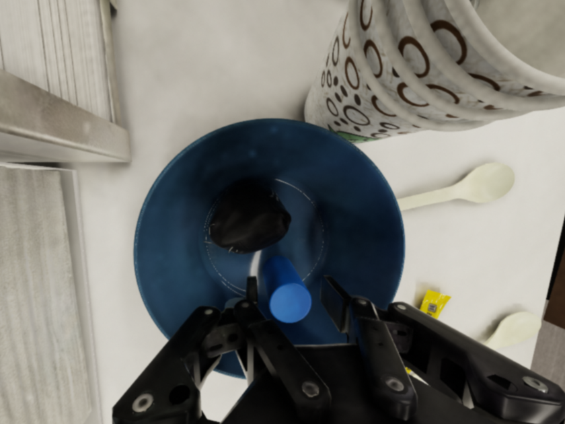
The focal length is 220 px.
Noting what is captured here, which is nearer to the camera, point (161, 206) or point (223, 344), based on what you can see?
point (223, 344)

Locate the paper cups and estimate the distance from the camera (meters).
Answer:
[414, 39], 0.071 meters

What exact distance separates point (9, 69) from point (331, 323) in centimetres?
23.6

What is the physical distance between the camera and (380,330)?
0.304 feet

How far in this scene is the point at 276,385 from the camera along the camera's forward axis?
70mm

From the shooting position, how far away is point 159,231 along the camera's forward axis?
0.14m

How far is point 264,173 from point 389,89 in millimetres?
116

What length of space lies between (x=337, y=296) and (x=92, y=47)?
0.23 metres

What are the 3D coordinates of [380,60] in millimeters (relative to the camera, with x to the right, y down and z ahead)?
(33, -54, 86)

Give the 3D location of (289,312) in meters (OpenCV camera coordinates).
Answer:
(0.003, 0.069, 0.147)

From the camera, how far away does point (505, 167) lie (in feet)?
0.76

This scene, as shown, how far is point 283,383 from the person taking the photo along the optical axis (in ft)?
0.21

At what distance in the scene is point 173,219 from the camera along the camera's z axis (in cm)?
14.9

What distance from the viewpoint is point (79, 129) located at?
11.7 cm

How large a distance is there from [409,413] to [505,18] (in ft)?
0.54

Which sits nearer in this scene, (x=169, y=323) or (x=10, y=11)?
(x=10, y=11)

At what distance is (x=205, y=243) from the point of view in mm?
191

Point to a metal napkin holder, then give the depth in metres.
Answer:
(9, 100), 0.080 metres

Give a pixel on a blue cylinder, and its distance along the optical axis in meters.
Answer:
[290, 305], 0.147 meters

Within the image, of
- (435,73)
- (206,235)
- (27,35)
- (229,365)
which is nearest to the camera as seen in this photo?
(435,73)
